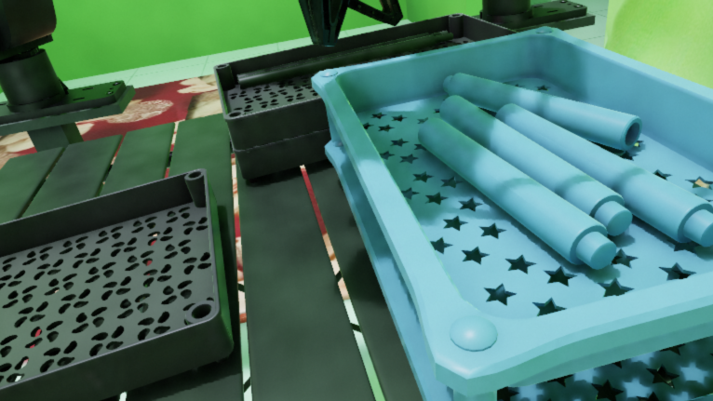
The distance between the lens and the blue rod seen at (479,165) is 0.24 m.
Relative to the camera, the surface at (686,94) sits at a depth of 0.25 m.
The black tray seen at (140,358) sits 0.23 m from the camera.
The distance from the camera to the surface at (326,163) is 0.43 m.
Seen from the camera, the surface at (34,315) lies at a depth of 0.30 m.
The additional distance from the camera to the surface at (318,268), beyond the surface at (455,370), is 0.18 m.
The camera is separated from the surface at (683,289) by 0.14 m.
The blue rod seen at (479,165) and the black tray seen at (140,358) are 0.18 m apart.
